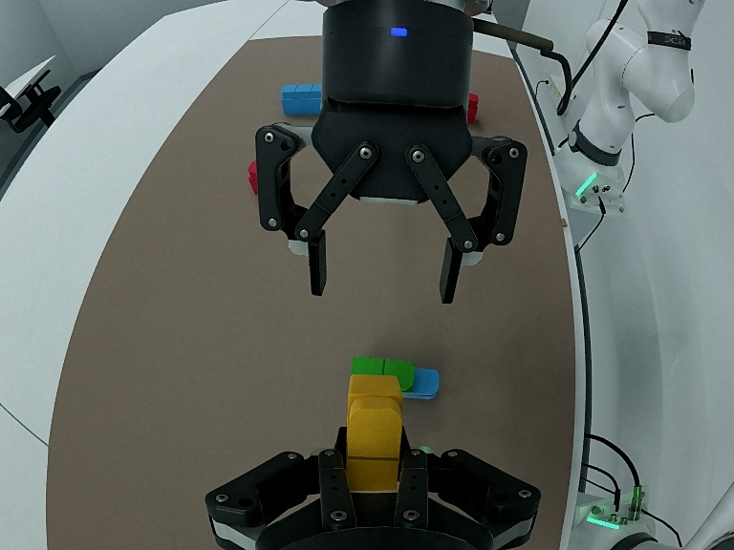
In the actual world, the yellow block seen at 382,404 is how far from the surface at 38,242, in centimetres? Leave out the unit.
84.8

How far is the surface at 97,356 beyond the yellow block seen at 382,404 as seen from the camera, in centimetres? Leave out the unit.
22.2

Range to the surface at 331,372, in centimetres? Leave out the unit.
37.7

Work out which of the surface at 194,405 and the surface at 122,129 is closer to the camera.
surface at 194,405

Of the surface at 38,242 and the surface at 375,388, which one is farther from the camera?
surface at 38,242

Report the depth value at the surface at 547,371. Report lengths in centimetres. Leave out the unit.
37.0

